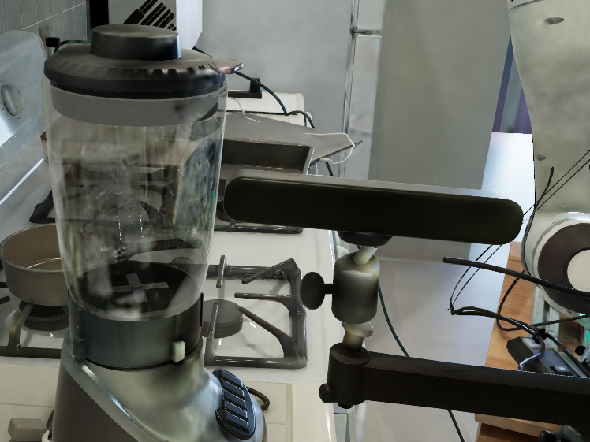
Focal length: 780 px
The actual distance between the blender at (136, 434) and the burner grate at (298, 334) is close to 1.2 ft.
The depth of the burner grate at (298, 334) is 3.2 ft.
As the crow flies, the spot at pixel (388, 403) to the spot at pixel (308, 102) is 3.2 ft.
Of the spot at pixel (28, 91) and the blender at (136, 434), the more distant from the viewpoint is the spot at pixel (28, 91).
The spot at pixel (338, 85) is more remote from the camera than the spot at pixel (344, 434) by 4.5 ft.
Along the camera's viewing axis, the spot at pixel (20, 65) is 4.4 ft out.
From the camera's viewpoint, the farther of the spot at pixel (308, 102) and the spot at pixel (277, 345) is the spot at pixel (308, 102).
